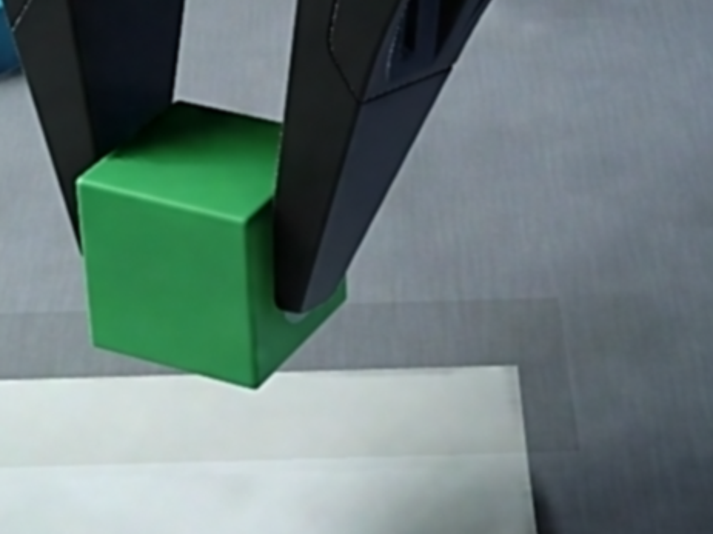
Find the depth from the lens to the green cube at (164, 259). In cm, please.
35.4 cm
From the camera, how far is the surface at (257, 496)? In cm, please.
39.2 cm
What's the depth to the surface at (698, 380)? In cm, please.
41.8 cm
